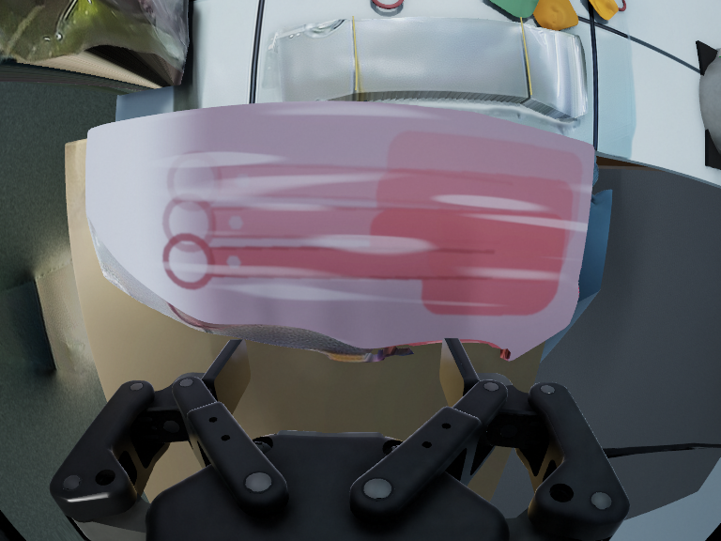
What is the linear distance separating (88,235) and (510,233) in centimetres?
25.1

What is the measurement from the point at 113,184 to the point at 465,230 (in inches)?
7.69

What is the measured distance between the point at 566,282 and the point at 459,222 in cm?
7.1

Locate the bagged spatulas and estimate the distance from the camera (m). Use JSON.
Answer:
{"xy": [282, 225], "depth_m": 0.168}

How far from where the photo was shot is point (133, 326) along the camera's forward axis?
19.7cm

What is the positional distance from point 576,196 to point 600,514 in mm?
153

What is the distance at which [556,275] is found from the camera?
16.9cm

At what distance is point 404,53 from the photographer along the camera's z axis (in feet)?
0.857

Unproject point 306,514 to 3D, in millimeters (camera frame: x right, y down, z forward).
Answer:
(-12, 52, 63)

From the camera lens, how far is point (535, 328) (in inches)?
6.97

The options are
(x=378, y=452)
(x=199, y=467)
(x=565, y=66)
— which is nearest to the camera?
(x=378, y=452)

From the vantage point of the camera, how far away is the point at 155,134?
15.7cm

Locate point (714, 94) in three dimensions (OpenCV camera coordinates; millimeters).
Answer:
(429, -213, 232)

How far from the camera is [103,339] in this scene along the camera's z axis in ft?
0.660

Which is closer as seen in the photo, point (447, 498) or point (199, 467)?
point (447, 498)

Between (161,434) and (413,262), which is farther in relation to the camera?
(413,262)

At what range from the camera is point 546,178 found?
156 mm

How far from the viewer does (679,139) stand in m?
0.277
